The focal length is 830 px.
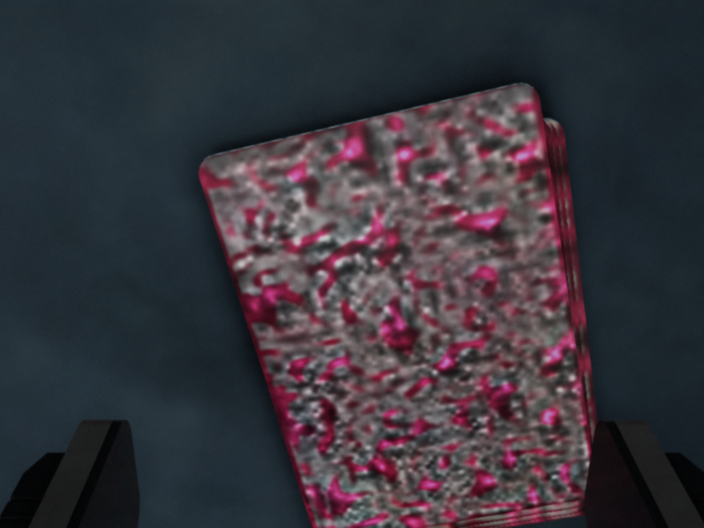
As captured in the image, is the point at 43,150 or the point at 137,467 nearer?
the point at 43,150

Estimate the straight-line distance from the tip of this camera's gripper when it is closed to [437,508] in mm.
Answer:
39

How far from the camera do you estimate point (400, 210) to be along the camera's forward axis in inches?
5.67

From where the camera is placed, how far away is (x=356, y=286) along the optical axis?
150 mm

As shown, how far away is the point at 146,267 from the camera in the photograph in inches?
6.08

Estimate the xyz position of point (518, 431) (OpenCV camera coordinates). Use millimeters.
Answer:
(33, 33, 163)

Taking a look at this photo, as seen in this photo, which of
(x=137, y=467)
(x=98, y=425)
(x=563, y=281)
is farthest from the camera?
(x=137, y=467)

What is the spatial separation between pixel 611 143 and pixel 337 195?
0.160ft

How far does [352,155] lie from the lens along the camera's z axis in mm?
140

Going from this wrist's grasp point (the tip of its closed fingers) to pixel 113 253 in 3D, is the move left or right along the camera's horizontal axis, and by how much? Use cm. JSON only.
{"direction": "left", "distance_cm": 4.6}

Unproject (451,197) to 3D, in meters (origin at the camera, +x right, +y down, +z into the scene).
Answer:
(0.017, -0.011, 0.143)

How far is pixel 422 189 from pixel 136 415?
0.248ft

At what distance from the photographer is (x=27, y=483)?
0.123m

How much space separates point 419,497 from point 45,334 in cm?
8.2

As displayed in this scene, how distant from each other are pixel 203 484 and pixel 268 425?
0.021m

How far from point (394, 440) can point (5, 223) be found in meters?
0.085

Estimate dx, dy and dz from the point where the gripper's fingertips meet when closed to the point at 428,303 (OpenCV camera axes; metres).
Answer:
(0.012, -0.025, 0.011)

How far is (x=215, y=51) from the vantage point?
13.8cm

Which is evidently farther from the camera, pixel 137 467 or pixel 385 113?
pixel 137 467

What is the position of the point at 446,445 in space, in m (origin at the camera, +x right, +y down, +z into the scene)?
(0.019, 0.036, 0.164)

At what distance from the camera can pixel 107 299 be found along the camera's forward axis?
0.157 metres

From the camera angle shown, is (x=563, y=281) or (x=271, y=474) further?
(x=271, y=474)

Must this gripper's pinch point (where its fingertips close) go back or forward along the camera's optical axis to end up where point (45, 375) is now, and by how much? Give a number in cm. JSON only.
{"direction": "forward", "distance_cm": 2.3}

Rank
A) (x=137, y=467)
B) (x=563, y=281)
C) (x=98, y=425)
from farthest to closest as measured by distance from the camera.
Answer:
(x=137, y=467) → (x=563, y=281) → (x=98, y=425)

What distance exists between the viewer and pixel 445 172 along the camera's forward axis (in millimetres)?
141

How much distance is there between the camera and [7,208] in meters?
0.150

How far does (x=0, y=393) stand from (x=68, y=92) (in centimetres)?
6.5
